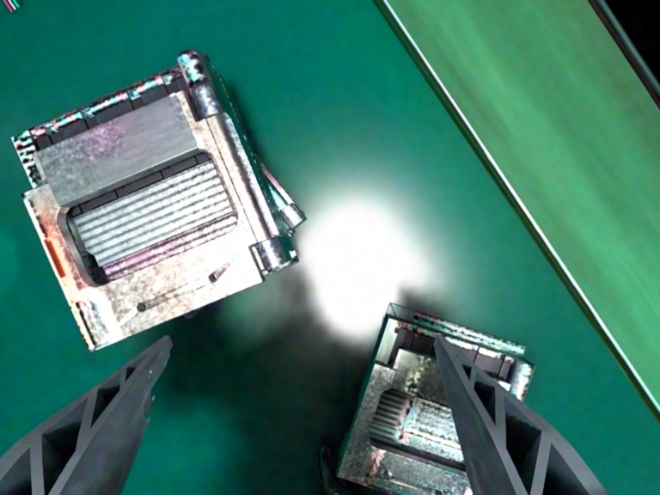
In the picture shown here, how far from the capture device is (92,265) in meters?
0.149

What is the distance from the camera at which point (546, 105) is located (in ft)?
0.648

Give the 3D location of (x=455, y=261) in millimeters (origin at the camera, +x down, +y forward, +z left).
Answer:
(7, 200, -65)

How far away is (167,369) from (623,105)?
275mm

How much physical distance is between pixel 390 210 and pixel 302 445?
0.439ft

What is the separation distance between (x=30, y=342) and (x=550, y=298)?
0.277 metres

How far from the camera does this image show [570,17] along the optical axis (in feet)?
0.641

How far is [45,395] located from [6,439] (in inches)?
1.31

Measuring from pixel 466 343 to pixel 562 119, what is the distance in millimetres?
125

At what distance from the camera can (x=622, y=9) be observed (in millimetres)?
196

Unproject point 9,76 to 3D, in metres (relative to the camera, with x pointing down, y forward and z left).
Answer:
(-0.089, 0.200, 0.167)

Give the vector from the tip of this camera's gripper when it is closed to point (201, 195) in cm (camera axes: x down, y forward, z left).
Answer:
(-4.8, 2.0, 3.8)

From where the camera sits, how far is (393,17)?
0.196 meters

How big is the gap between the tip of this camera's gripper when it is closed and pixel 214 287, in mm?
37

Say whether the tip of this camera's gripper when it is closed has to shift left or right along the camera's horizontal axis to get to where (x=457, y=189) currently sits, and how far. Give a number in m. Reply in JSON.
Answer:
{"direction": "right", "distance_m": 0.074}

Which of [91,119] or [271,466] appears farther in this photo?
[271,466]

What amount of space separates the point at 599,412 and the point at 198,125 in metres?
0.238

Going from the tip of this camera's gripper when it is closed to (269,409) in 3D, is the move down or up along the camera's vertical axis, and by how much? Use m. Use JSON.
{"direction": "down", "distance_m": 0.058}

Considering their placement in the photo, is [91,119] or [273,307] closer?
[91,119]

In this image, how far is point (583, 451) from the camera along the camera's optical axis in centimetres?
20.3

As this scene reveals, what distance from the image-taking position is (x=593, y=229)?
0.200 metres

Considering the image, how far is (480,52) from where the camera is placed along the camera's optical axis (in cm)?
19.7

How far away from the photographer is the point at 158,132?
5.07 inches

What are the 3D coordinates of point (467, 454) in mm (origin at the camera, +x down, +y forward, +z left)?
(52, 96, -35)

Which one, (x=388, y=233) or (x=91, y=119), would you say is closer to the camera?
(x=91, y=119)
